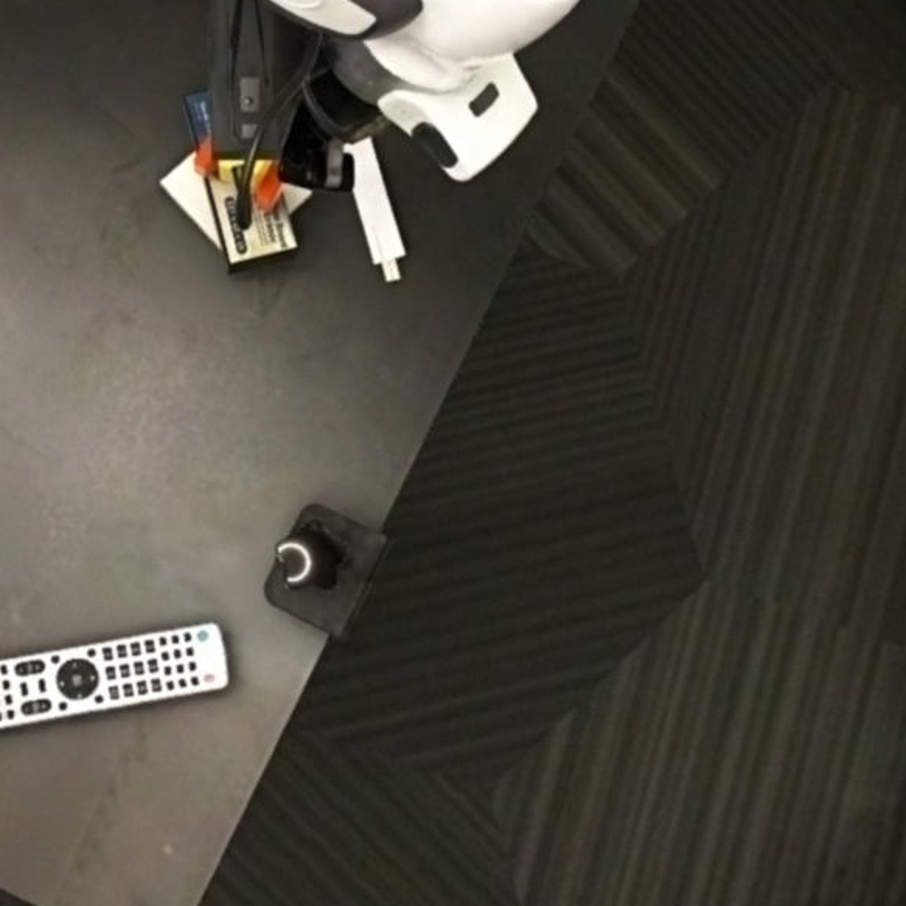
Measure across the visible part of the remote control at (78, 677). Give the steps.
True span ≈ 4.8 cm
Endpoints: (73, 644), (85, 712)
Span in the image = √((85 - 73)² + (712 - 644)²) = 69 px
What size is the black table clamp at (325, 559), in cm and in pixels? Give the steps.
True span ≈ 7.8 cm
Endpoints: (296, 618), (347, 517)
Span in the image = √((347 - 296)² + (618 - 517)²) = 113 px
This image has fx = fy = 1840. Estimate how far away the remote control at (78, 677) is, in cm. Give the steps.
Distance = focal length × true span / span in the image = 1840 × 4.8 / 69 = 128.0 cm
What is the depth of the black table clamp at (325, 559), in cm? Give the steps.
Distance = focal length × true span / span in the image = 1840 × 7.8 / 113 = 127.0 cm
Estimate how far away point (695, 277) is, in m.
2.221
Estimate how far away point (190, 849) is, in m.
1.291
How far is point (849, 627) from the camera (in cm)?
219.2
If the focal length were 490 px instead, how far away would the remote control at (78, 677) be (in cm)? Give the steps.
Distance = focal length × true span / span in the image = 490 × 4.8 / 69 = 34.1 cm
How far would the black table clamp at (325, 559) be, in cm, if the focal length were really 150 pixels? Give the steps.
Distance = focal length × true span / span in the image = 150 × 7.8 / 113 = 10.4 cm
